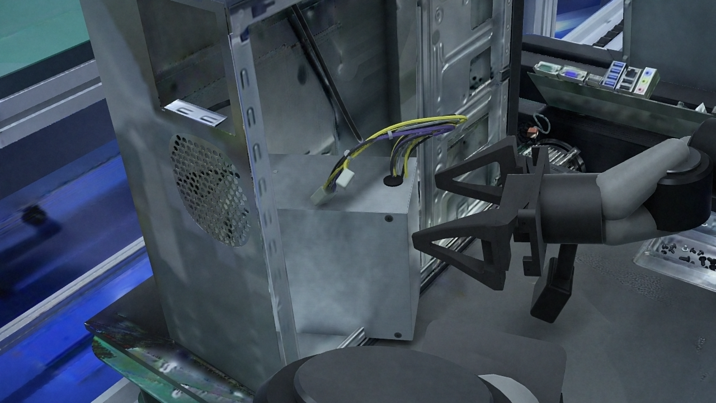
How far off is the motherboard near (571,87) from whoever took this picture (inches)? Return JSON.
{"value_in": 37.6}
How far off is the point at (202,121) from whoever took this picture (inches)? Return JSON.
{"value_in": 19.7}
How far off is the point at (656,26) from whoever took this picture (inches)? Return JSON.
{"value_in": 41.3}
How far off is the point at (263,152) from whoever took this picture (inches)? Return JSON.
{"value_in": 19.3}
